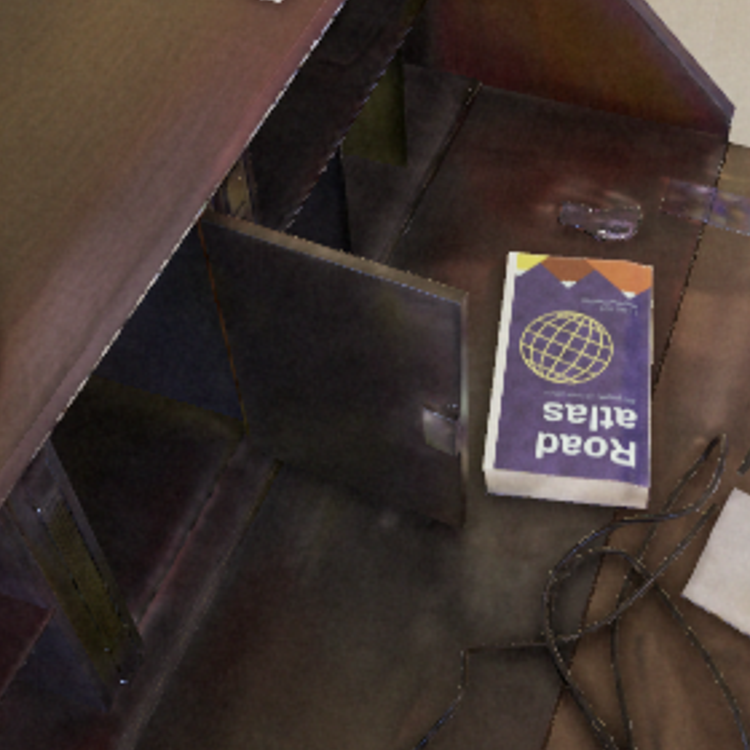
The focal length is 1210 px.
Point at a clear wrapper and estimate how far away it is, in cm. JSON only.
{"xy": [585, 220], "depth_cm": 94.7}
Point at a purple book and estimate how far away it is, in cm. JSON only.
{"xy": [590, 421], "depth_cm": 79.4}
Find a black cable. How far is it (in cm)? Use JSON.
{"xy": [553, 646], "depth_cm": 71.0}
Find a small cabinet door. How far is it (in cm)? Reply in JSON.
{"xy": [314, 317], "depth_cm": 66.6}
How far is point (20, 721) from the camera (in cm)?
69.7
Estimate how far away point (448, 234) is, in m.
0.95
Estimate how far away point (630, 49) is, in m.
0.98
